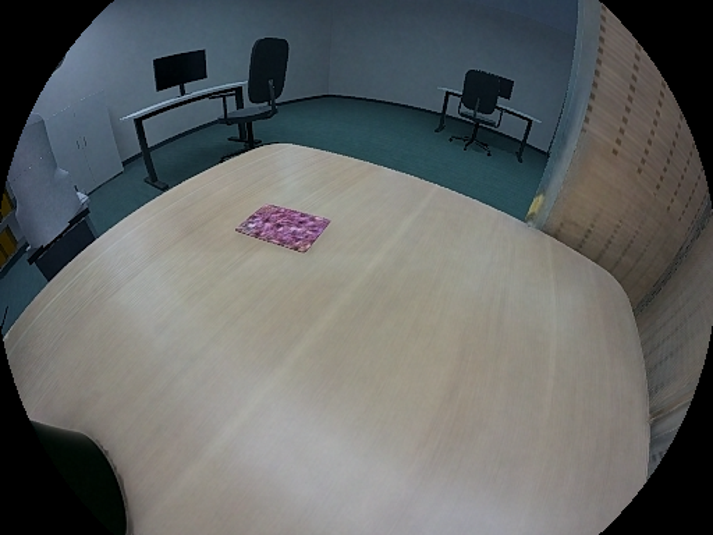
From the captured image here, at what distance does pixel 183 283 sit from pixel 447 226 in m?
0.272

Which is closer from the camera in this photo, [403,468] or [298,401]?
[403,468]

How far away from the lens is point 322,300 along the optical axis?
0.181 metres

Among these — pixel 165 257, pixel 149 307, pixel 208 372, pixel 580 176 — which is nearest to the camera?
pixel 208 372

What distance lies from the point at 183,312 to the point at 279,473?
0.135 meters

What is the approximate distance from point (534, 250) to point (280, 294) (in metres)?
0.285

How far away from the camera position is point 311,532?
0.072m

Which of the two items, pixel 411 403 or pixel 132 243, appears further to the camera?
pixel 132 243

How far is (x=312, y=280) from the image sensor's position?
0.193m

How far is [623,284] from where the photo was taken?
1.008 feet

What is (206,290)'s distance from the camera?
0.579ft

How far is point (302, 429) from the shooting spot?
4.54 inches

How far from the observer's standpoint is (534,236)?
272 millimetres

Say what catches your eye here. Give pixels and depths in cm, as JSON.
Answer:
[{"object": "purple patterned card", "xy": [297, 237], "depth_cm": 22.7}]

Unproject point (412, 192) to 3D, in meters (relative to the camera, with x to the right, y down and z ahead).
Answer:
(0.074, -0.098, 0.311)

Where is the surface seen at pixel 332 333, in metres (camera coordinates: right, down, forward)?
(-0.016, 0.044, 0.162)

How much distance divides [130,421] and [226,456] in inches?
3.04

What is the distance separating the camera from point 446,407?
0.420ft
